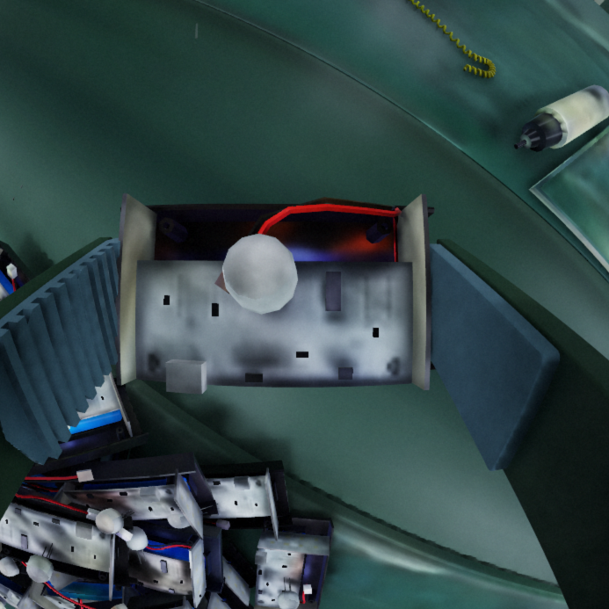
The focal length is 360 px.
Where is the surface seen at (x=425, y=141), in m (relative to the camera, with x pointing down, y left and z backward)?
(-0.122, -0.094, -0.245)

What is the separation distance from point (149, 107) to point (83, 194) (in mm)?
86

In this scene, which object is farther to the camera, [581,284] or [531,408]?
[581,284]

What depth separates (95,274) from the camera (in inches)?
2.46

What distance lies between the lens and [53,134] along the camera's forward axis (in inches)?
9.09

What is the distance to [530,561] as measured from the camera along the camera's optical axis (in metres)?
0.257

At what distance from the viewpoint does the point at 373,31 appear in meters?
0.245

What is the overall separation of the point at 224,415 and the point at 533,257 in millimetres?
265

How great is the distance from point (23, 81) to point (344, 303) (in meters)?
0.380

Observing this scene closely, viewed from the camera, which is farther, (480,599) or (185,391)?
(480,599)

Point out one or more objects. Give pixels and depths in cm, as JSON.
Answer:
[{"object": "white panel", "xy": [374, 318], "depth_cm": 8.4}]

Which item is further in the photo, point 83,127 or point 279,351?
point 83,127

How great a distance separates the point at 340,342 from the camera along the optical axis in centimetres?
8.4

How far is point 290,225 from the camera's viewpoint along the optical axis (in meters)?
0.102

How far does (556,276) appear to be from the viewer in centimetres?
25.2

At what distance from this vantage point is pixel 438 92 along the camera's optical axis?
0.246m

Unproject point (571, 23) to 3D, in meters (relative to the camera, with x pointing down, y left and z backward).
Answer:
(-0.358, -0.365, -0.282)

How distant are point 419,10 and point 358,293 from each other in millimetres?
336
